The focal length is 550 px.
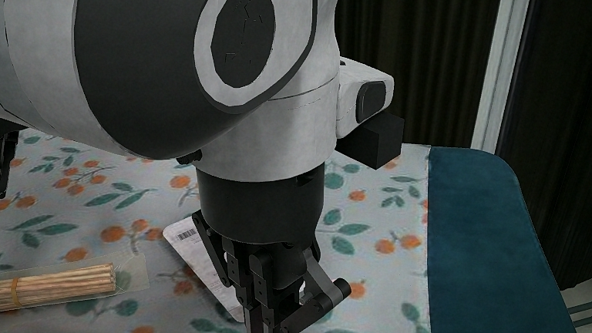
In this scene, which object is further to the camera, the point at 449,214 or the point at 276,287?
the point at 449,214

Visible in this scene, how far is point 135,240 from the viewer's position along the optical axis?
64.2 cm

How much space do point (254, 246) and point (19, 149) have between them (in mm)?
604

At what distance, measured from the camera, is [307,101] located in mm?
262

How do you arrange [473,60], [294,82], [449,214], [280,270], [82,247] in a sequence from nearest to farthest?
[294,82] < [280,270] < [82,247] < [449,214] < [473,60]

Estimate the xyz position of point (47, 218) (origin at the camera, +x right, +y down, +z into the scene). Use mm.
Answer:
(-304, 64, 675)

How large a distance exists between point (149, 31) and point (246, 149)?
12.2cm

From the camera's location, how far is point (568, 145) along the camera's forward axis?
3.388 feet

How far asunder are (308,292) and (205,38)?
210 mm

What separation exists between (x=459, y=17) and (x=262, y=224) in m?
0.723

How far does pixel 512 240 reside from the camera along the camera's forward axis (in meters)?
0.644

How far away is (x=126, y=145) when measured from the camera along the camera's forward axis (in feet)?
0.557

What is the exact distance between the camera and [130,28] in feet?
0.480

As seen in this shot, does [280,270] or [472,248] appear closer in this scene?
[280,270]

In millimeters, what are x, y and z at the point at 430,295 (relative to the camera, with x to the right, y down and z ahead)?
(139, 134, 572)

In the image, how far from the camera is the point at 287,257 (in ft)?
1.059

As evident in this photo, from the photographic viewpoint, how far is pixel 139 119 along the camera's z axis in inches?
6.35

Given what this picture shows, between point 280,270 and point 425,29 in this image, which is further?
point 425,29

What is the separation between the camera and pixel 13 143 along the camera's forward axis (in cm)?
48.0

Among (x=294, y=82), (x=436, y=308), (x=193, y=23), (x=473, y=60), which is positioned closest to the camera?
(x=193, y=23)

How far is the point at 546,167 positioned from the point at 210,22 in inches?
40.13

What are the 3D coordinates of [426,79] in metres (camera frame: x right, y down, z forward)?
(0.233, -0.155, 0.985)

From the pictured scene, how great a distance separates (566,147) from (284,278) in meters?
0.873
